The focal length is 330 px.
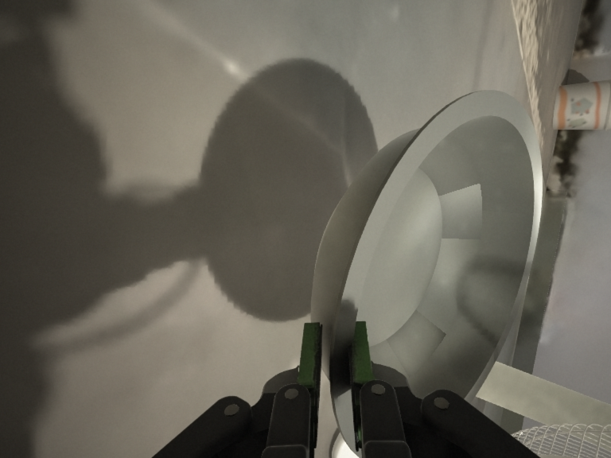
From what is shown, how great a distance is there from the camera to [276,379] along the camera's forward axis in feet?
0.408

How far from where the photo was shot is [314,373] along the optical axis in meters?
0.121

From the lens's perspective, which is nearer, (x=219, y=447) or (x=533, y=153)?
(x=219, y=447)

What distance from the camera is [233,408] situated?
106 millimetres

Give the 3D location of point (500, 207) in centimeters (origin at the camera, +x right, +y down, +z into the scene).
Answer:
(15.4, -1.7, 25.1)

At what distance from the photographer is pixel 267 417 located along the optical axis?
10.8 centimetres

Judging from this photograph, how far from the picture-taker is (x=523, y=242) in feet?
0.823

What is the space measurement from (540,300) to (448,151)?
1801 millimetres

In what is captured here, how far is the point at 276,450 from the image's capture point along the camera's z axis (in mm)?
87

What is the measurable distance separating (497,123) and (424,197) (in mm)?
77

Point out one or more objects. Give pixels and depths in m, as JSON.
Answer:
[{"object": "white orange container", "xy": [597, 113], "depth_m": 1.363}]

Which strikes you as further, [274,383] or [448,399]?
[274,383]

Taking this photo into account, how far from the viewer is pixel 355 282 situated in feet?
0.418

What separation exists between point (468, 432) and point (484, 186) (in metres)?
0.205

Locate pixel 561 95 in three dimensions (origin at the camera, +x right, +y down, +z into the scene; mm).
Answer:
(1178, -614, 1445)

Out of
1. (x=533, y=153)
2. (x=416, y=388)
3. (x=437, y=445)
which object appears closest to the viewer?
(x=437, y=445)

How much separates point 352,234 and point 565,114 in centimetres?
183.1

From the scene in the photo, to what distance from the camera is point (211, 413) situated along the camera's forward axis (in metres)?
0.105
